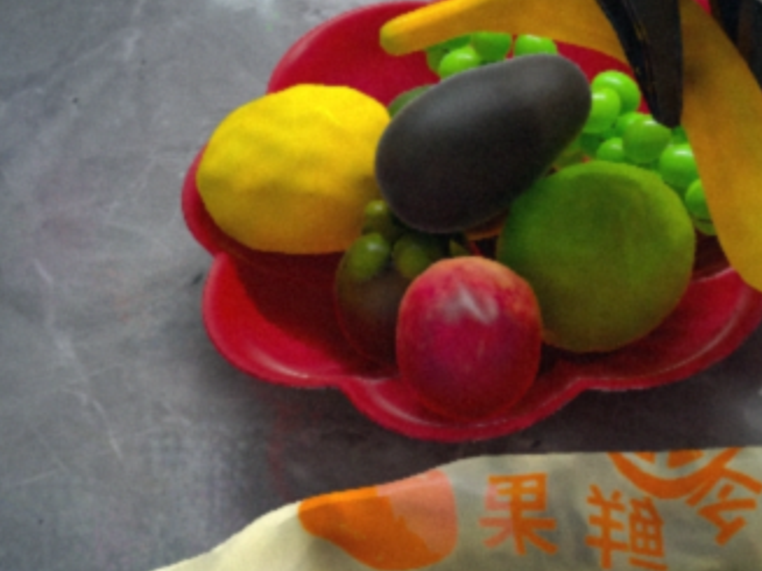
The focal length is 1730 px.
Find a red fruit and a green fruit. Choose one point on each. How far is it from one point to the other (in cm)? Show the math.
Red fruit: at (448, 348), depth ≈ 58.5 cm
Green fruit: at (588, 266), depth ≈ 60.9 cm
Gap in the image plane ≈ 5.7 cm
Depth gap = 60.9 − 58.5 = 2.4 cm
Total distance = √(gap in the image plane² + depth gap²) = √(5.7² + 2.4²) = 6.2 cm
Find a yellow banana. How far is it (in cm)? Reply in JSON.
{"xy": [756, 194], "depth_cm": 49.8}
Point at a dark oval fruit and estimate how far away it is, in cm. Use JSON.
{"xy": [539, 108], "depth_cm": 63.5}
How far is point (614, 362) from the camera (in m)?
0.644
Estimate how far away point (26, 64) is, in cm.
86.1
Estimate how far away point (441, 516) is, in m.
0.511
